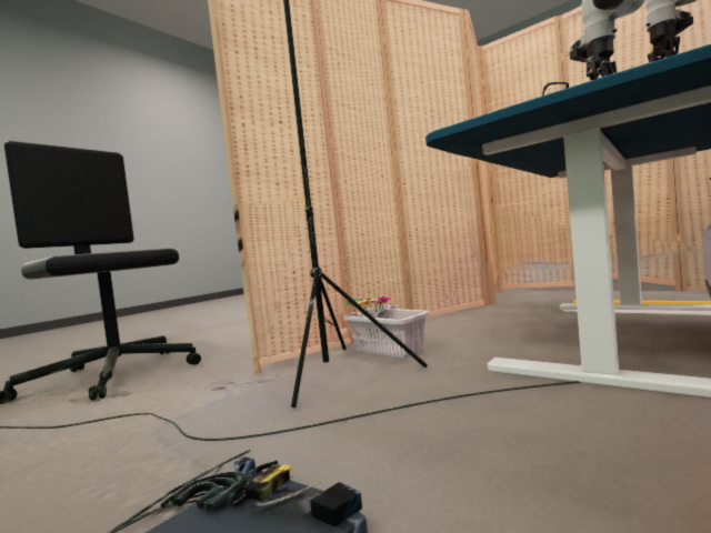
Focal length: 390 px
The distance of the office chair at (x=121, y=262) from the small yellow black block at (x=279, y=472) is about 4 ft.
In camera coordinates, the black tripod at (x=319, y=287) has a depth of 4 ft.
distance from pixel (x=463, y=100) to the black tripod at (x=319, y=287) is roughly 5 ft
Relative to the camera, the office chair at (x=121, y=262) sits at a depth of 5 ft.
Of the small yellow black block at (x=279, y=472) and pixel (x=591, y=215), nearest the camera position is the small yellow black block at (x=279, y=472).
The camera depth at pixel (x=561, y=305) is 6 ft.
Ranking pixel (x=537, y=212) and pixel (x=463, y=100) by depth, the farther comes out as pixel (x=537, y=212).
